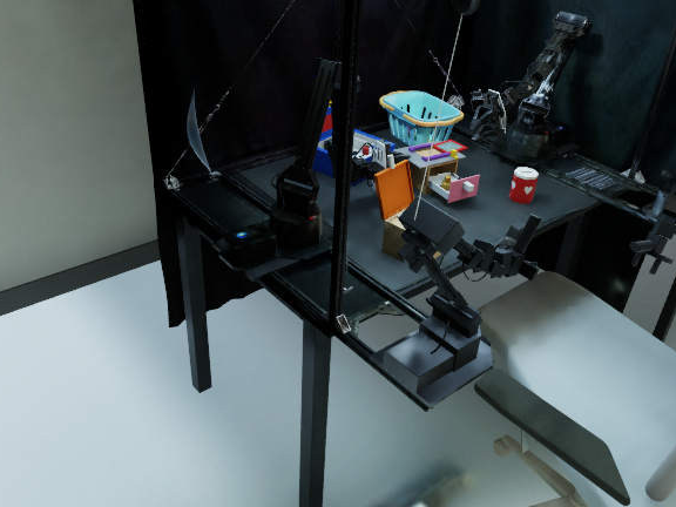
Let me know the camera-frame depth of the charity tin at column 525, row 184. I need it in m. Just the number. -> 1.9
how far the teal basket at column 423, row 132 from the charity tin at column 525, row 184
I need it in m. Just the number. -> 0.4
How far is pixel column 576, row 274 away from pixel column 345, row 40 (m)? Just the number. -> 1.7
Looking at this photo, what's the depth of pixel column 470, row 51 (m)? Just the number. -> 2.4
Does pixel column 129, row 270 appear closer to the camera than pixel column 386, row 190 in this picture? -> no
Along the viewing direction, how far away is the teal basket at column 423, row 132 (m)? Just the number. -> 2.1
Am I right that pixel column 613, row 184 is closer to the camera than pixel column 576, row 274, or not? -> yes
